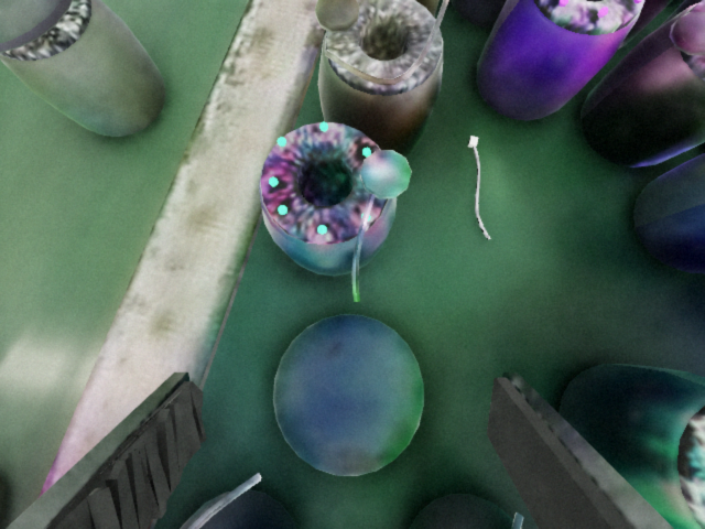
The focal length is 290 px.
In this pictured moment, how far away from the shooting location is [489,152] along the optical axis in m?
0.148

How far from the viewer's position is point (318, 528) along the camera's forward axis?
117 millimetres

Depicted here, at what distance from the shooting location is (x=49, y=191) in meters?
0.151

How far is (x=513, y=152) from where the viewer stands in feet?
0.487

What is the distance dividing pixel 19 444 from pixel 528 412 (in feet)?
0.661

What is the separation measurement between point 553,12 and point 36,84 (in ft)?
0.681

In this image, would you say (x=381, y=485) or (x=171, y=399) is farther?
(x=381, y=485)

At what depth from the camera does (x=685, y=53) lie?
106 mm

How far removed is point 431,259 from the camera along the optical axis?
0.138 m

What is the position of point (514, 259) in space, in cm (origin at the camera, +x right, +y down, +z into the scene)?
(7.7, -0.2, 13.8)

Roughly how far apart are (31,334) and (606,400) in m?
0.245

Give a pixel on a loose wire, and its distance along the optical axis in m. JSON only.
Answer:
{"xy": [473, 144], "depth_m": 0.146}

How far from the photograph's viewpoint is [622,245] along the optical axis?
0.139m

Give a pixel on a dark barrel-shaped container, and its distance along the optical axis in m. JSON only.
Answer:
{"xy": [321, 182], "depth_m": 0.104}

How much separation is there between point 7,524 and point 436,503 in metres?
0.179

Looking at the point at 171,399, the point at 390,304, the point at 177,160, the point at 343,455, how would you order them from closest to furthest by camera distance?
the point at 171,399
the point at 343,455
the point at 390,304
the point at 177,160

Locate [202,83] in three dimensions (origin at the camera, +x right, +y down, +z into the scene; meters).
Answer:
(-0.084, -0.102, 0.163)

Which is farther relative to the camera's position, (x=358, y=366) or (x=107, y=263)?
(x=107, y=263)

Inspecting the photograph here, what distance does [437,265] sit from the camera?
0.137 metres
